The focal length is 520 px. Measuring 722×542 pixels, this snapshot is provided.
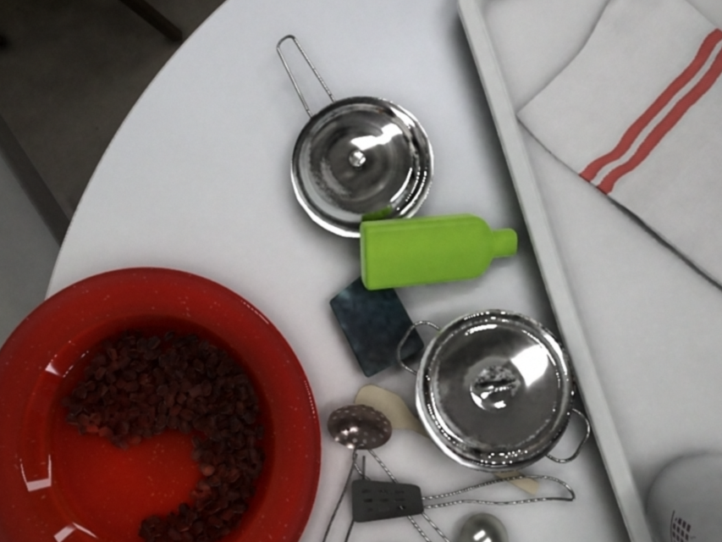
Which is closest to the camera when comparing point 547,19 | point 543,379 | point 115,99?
point 543,379

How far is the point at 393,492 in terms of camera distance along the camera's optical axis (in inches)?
14.58

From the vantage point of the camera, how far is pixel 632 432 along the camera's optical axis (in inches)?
14.17

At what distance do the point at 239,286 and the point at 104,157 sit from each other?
152 millimetres

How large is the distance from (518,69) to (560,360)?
0.692 ft

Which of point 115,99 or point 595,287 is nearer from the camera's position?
point 595,287

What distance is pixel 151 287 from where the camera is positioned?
0.39m

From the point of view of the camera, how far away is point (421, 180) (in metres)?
0.36

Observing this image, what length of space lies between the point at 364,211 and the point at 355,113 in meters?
0.07

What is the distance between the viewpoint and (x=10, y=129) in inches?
47.56

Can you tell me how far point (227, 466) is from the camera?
0.38 meters

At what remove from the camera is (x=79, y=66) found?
1215 mm

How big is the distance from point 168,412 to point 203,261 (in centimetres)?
11.7

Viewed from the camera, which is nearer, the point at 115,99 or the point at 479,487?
the point at 479,487

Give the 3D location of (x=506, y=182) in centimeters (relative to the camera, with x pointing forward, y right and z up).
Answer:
(38.4, 10.7, 6.5)

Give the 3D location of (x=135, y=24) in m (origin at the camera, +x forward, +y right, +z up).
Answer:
(1.208, -0.520, 0.565)

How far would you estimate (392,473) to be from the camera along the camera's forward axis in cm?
38.0

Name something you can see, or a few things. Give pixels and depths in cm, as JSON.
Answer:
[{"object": "green bottle", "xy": [432, 256], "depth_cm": 35.2}, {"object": "white striped towel", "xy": [679, 85], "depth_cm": 36.9}, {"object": "steel lidded pan", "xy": [409, 212], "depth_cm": 36.2}, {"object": "red plate", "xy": [85, 535], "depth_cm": 39.4}]
